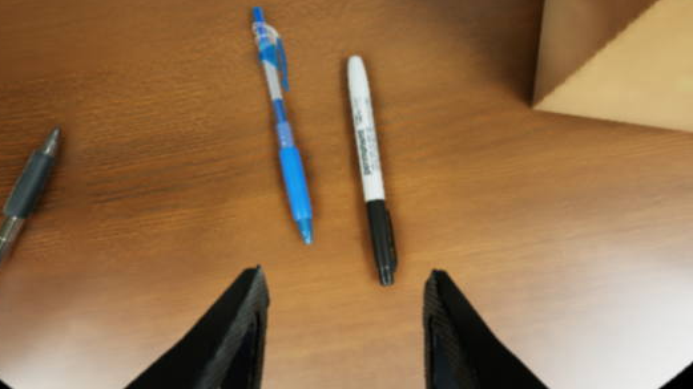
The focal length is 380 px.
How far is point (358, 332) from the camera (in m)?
0.22
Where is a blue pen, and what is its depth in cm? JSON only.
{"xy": [301, 211], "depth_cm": 21.6}
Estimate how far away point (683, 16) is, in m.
0.14
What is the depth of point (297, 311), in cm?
22.3
